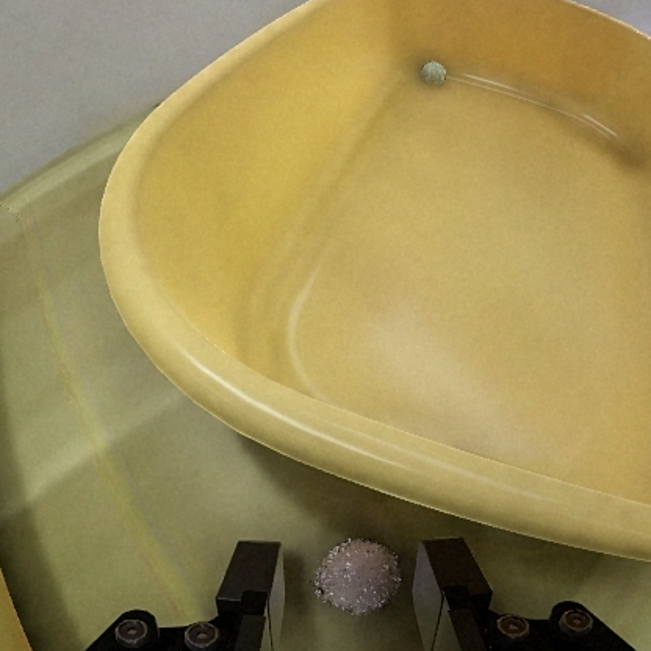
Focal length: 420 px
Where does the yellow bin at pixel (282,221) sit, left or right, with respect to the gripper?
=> Going by the photo, left.
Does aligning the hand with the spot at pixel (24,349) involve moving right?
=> Nope
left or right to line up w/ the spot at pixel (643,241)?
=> right
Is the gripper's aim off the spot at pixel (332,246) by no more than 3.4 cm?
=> Nope
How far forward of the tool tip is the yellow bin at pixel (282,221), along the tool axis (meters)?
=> 0.058 m or so.
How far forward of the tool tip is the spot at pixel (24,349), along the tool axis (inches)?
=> I'd say 1.9 in.
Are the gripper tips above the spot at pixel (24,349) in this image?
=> Nope.
